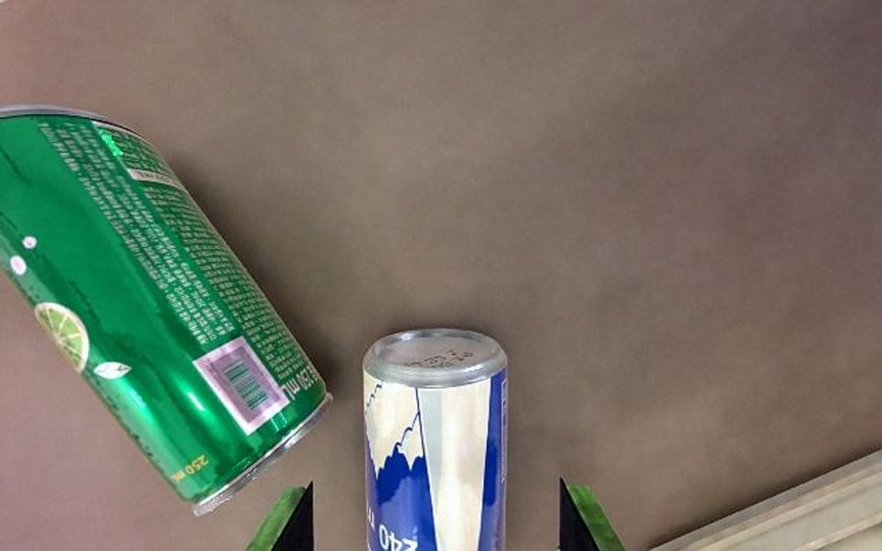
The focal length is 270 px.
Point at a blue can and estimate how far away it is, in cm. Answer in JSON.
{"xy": [437, 400], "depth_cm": 7.7}
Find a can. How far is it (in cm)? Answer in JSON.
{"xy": [69, 186], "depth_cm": 8.0}
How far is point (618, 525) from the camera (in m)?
0.14
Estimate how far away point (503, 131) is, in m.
0.12
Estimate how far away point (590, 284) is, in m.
0.13
